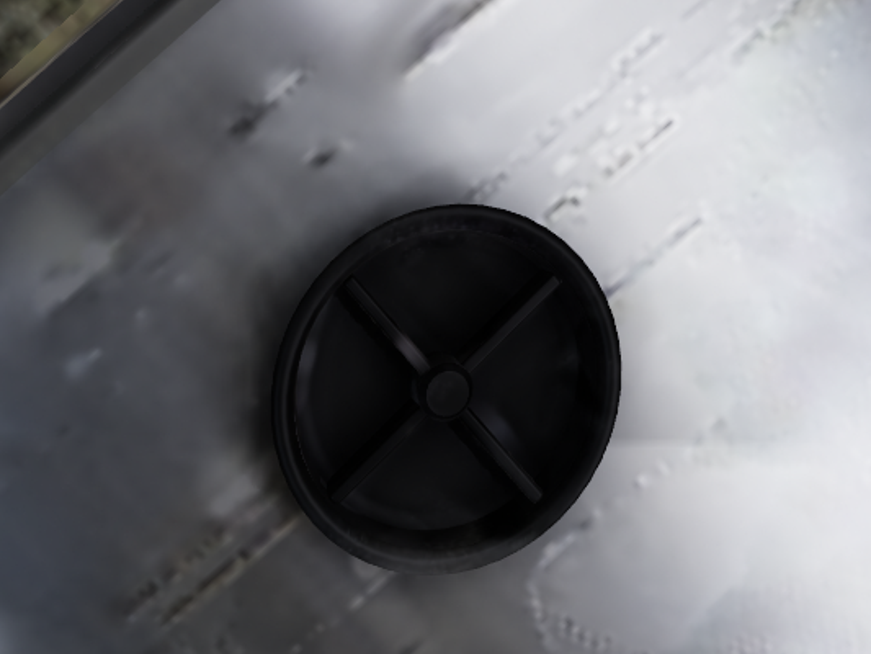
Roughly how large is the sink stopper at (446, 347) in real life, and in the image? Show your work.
Real size ≈ 9.0 cm
Edges: (446, 204), (446, 573)
Size in the image = 573 - 204 = 369 px
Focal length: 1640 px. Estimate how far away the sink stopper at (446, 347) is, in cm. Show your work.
Distance = focal length * real size / size in the image = 1640 * 9.0 / 369 = 40.0 cm
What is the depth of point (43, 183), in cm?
40.5
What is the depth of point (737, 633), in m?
0.436
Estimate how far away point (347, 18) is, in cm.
40.6
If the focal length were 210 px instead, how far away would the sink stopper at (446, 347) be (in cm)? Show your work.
Distance = focal length * real size / size in the image = 210 * 9.0 / 369 = 5.1 cm
